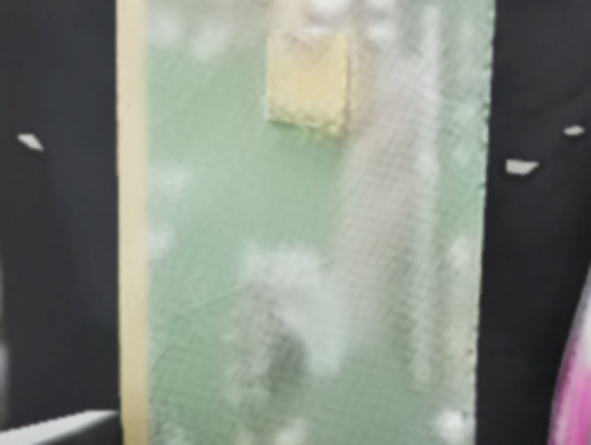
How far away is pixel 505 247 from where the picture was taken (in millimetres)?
173

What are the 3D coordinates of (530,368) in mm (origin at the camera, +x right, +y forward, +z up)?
(35, 175, -22)

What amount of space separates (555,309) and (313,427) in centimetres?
7.7

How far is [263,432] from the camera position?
0.107 meters

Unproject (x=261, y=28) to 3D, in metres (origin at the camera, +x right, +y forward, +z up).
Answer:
(-0.003, 0.103, 0.017)

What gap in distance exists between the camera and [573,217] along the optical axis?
0.566 feet

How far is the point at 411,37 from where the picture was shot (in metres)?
0.103

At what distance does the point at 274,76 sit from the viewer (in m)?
0.102

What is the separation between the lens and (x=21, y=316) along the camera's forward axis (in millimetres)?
178

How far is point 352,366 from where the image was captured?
0.347 ft

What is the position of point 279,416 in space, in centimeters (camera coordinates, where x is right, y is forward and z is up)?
(-0.1, 10.7, -1.7)

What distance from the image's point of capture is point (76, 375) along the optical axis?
0.584ft

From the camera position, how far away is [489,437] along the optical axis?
176mm
